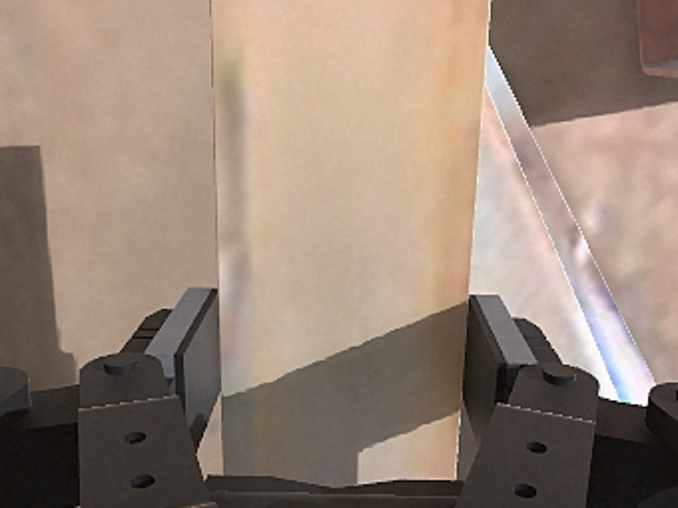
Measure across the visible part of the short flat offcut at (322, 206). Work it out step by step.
True size ~ 5.1 cm
Endpoints: (215, 209), (476, 202)
Apparent size = sqrt((476 - 215)**2 + (209 - 202)**2) = 261 px
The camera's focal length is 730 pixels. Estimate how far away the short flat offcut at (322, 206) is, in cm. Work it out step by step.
Distance from the camera = focal length * true size / apparent size = 730 * 5.1 / 261 = 14.3 cm
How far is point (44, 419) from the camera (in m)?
0.106
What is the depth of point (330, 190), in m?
0.142
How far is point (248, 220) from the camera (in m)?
0.143
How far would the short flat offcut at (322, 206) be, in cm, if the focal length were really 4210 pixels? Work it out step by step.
Distance from the camera = focal length * true size / apparent size = 4210 * 5.1 / 261 = 82.3 cm
